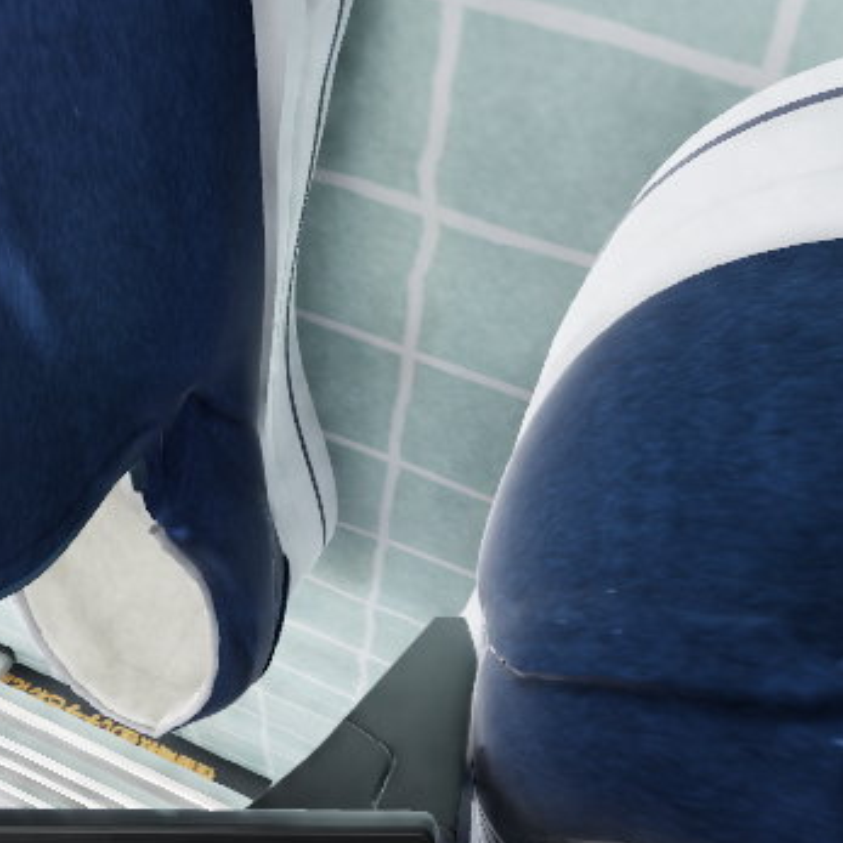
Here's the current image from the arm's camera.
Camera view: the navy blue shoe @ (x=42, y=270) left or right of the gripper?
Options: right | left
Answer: left
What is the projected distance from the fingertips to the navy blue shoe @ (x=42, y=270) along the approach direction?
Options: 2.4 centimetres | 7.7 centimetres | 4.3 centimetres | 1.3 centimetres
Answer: 2.4 centimetres
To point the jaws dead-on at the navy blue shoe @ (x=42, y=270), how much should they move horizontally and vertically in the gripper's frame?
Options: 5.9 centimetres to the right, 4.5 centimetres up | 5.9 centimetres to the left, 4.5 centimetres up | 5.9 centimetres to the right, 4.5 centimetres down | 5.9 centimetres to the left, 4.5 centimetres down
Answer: 5.9 centimetres to the left, 4.5 centimetres up
